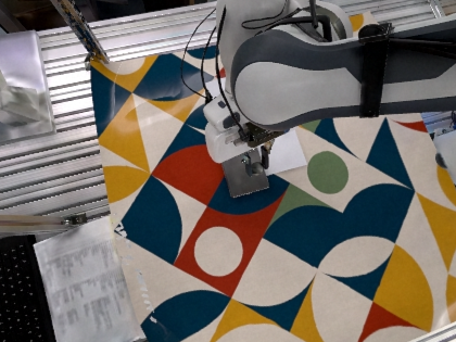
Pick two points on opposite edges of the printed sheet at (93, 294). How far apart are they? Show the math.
True size ≈ 17.5 cm
Endpoints: (49, 305), (126, 286)
Apparent size = √((126 − 49)² + (305 − 286)²) = 79 px
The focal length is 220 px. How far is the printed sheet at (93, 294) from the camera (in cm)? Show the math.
Distance = focal length × true size / apparent size = 220 × 17.5 / 79 = 48.7 cm
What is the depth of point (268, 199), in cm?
58.5
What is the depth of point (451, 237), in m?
0.61
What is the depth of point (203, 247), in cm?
55.0
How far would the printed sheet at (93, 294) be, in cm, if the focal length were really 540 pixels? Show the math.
Distance = focal length × true size / apparent size = 540 × 17.5 / 79 = 119.6 cm
